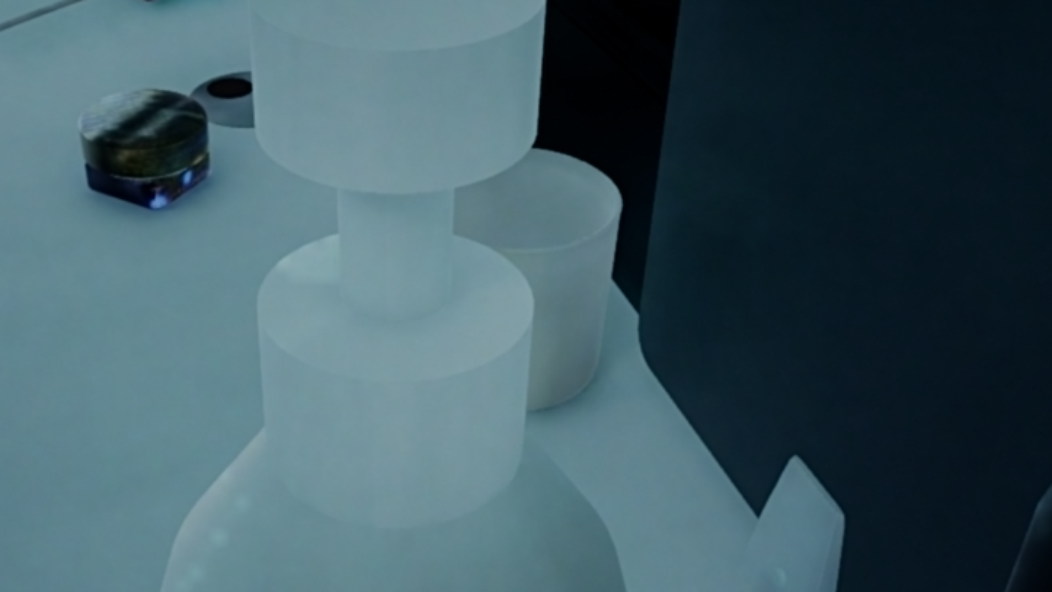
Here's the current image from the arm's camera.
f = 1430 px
1. Width of the small jar greater than 1 inch?
Yes
2. Say how far the white pump bottle @ [448, 581] is from the small jar @ [144, 162].
Approximately 21.4 inches.
3. Which would the camera see as farther away: the white pump bottle @ [448, 581] or the small jar?
The small jar is more distant.
